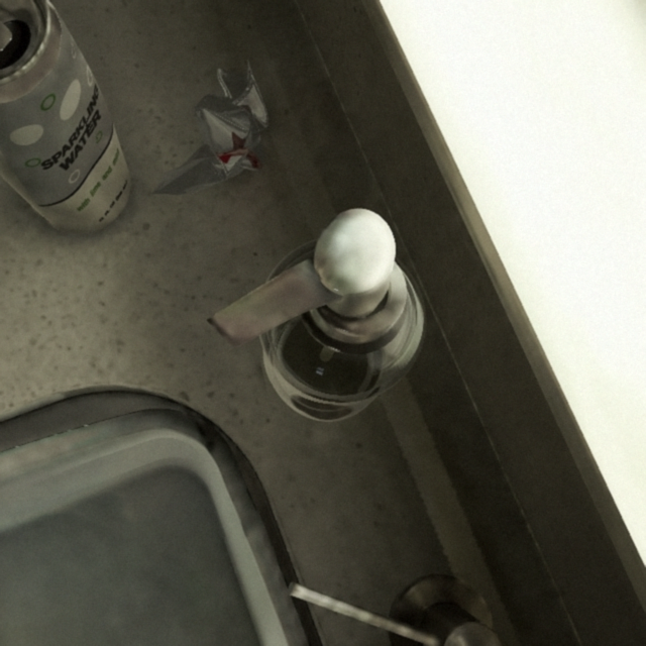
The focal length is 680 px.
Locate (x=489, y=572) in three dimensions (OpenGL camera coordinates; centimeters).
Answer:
(8.9, -13.5, -36.8)

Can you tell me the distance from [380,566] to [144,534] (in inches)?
10.94

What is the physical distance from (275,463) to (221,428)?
0.035 m

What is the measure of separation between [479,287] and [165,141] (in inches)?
8.43

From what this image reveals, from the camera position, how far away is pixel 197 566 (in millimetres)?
569

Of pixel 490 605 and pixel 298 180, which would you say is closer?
pixel 490 605

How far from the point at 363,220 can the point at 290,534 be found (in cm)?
21.9

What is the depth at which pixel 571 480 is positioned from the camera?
0.974 feet

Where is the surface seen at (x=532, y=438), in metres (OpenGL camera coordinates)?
(0.099, -0.055, -0.323)

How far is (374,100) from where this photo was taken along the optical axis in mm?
363

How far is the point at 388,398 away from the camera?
0.385m

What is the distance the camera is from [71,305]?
15.21 inches

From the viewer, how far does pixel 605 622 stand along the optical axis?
31.9 centimetres

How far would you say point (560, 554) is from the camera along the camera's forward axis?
1.126 feet

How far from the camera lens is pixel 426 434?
0.382 metres

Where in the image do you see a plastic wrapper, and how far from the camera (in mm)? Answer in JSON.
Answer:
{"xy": [242, 143], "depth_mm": 397}

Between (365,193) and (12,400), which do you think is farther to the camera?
(365,193)
